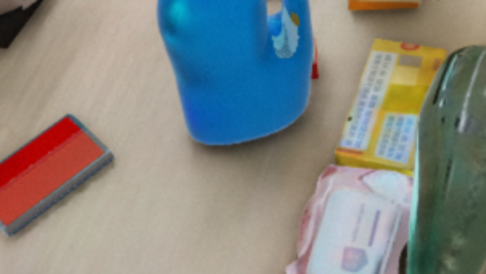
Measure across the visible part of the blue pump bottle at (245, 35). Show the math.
Actual size ≈ 12.6 cm
Opposite edges: (167, 55), (310, 19)
Apparent size = √((310 - 167)² + (55 - 19)²) = 147 px
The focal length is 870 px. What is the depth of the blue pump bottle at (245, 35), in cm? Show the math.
Distance = focal length × actual size / apparent size = 870 × 12.6 / 147 = 74.6 cm
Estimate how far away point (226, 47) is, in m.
0.726
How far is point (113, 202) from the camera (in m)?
0.818
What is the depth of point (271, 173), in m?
0.812
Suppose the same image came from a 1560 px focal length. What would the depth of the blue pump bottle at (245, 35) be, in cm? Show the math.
Distance = focal length × actual size / apparent size = 1560 × 12.6 / 147 = 133.7 cm
